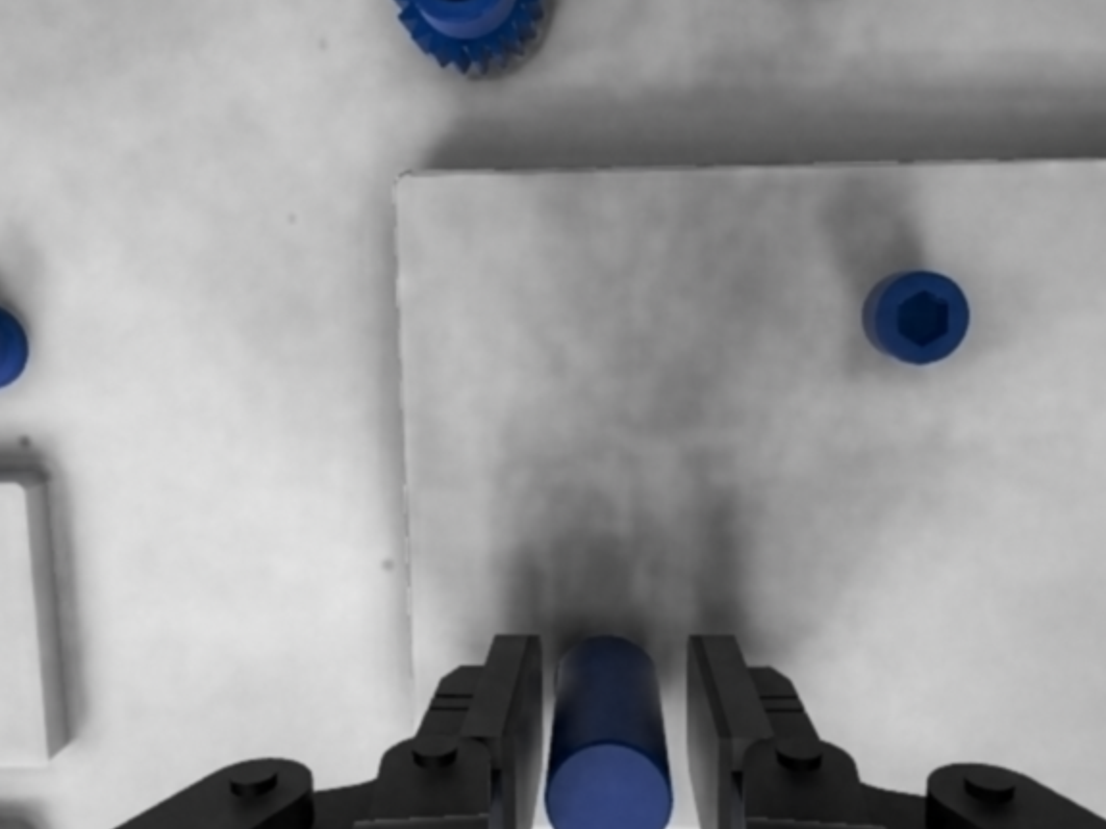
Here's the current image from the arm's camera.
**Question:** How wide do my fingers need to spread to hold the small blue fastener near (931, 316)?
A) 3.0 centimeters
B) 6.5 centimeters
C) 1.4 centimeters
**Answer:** C) 1.4 centimeters

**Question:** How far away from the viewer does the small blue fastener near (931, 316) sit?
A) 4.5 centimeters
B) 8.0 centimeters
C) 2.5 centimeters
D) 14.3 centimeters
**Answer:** D) 14.3 centimeters

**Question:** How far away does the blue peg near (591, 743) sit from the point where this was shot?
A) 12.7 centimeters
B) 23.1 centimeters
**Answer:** A) 12.7 centimeters

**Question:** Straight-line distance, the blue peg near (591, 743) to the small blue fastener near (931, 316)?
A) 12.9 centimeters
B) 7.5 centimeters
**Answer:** B) 7.5 centimeters

